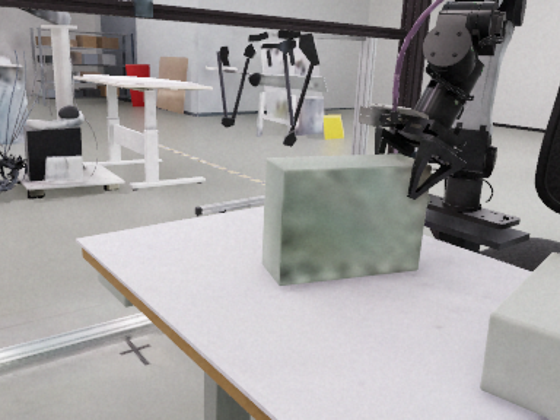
- viewer distance to the grey-green box @ (327, 242): 67.6 centimeters
- pixel (476, 28) distance from lens: 69.7 centimeters
- range the grey-green box @ (327, 242) to pixel (148, 9): 105.4 centimeters
- sensor-to-pixel (486, 355) distance: 46.1 centimeters
- nearest to cam (pixel (148, 9)|pixel (296, 390)): Pixel (296, 390)
- pixel (308, 254) camera range: 67.1 centimeters
- distance from camera to pixel (220, 359): 50.7 centimeters
